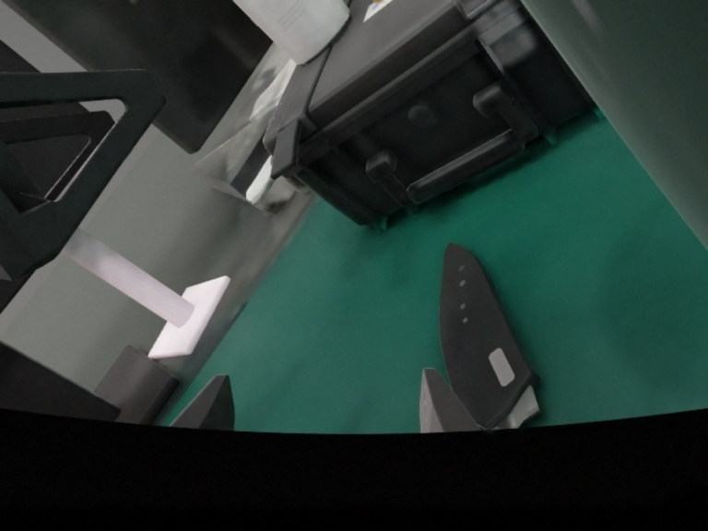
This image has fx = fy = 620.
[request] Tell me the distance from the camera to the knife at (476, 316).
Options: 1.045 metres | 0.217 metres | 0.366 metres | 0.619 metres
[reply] 0.366 metres
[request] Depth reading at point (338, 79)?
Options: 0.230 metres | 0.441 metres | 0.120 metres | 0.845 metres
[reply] 0.441 metres
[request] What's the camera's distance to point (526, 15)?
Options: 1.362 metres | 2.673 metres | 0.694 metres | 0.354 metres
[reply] 0.354 metres
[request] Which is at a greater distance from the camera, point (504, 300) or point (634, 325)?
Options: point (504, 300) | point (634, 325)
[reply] point (504, 300)
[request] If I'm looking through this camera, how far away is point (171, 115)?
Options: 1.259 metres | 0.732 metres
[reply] 0.732 metres
